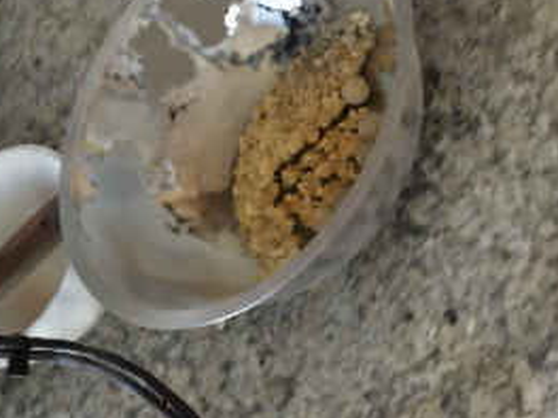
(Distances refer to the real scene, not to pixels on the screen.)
The distance of the point at (344, 183) from the point at (436, 276) is about 10 centimetres.
From the viewpoint of this photo, the point at (506, 20) is 281 centimetres away.
The Euclidean distance from the point at (77, 336) to the point at (506, 20) measures 30 centimetres.
The point at (329, 194) lies at a distance from the point at (255, 96) of about 10 centimetres.
Seen from the camera, the point at (255, 96) lies at a depth of 291 centimetres.
The camera is separated from the point at (329, 194) by 284 centimetres.
The estimated depth of the point at (344, 183) from the camera is 284 centimetres.
